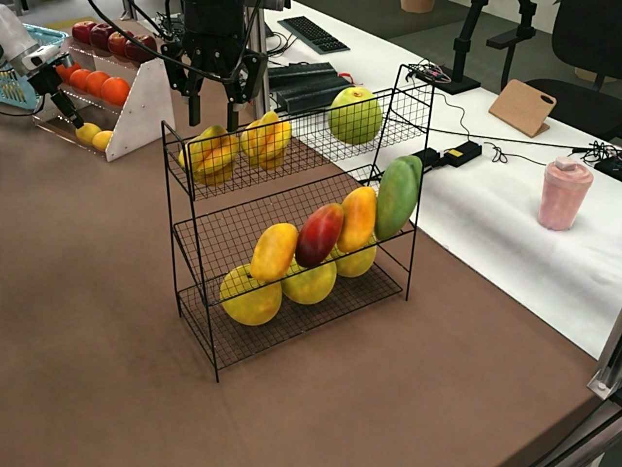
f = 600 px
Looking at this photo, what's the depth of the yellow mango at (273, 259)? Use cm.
about 95.0 cm
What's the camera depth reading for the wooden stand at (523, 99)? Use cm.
about 179.5 cm
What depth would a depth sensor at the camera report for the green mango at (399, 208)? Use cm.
about 101.8 cm
